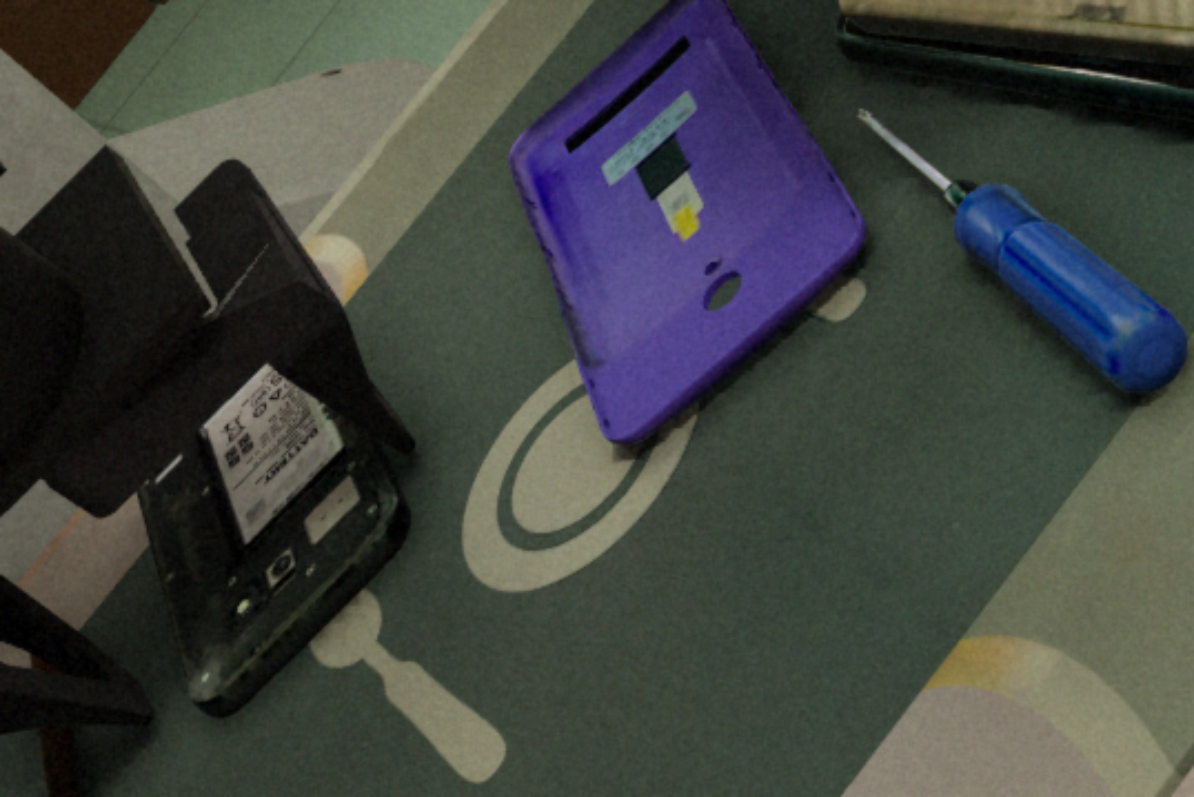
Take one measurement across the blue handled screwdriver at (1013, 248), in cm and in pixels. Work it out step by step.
True size ≈ 1.4 cm
Edge pixels: (994, 271), (1042, 215)
Size in pixels = √((1042 - 994)² + (271 - 215)²) = 74 px
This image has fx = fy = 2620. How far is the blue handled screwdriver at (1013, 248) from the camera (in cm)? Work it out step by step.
Distance from the camera = focal length × true size / size in pixels = 2620 × 1.4 / 74 = 49.6 cm
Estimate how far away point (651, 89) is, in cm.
67.5
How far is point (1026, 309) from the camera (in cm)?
51.3
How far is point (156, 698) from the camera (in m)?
0.653
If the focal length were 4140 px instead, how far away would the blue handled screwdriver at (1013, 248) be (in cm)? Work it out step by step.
Distance from the camera = focal length × true size / size in pixels = 4140 × 1.4 / 74 = 78.3 cm
